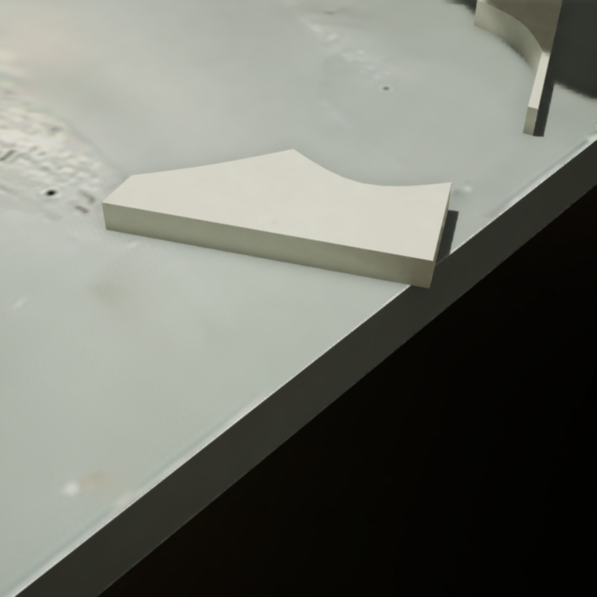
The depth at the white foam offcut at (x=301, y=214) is 26 centimetres.
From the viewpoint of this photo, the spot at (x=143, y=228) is 26 centimetres away.
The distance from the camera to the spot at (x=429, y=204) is 26 centimetres.
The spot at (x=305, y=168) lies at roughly 27 centimetres from the camera.
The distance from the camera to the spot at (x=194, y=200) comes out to 26 centimetres.
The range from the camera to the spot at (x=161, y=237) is 26 centimetres.
